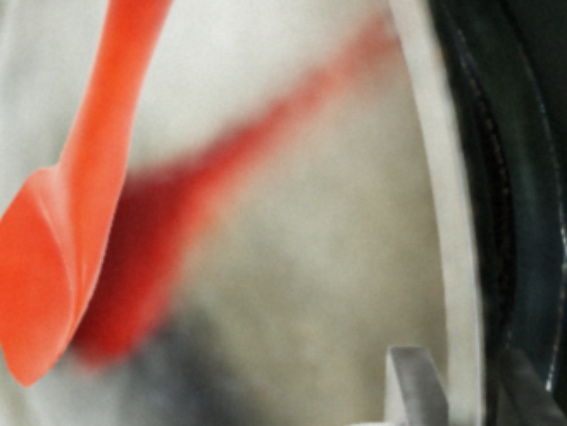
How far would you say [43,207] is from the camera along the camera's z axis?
281 mm

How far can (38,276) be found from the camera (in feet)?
1.03

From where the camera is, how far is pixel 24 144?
32.3 cm

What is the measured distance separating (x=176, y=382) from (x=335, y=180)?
0.09m

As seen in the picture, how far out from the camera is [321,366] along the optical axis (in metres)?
0.21

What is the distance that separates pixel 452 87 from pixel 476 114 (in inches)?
5.19

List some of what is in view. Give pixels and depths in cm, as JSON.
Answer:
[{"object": "red utensil", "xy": [50, 259], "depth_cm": 30.7}]

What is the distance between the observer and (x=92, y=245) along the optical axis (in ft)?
0.84

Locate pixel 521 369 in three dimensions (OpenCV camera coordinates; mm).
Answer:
(40, 27, 154)

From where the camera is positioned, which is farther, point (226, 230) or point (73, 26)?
point (73, 26)

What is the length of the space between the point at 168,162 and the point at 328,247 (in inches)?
2.63

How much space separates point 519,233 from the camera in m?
0.23

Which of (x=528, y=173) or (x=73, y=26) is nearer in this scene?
(x=528, y=173)

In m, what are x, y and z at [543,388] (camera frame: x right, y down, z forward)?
(0.042, 0.028, 0.147)

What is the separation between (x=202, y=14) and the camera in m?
0.23

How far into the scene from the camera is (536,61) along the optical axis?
0.22 m

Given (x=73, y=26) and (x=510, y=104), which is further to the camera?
(x=73, y=26)

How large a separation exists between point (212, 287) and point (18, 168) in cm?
12.3
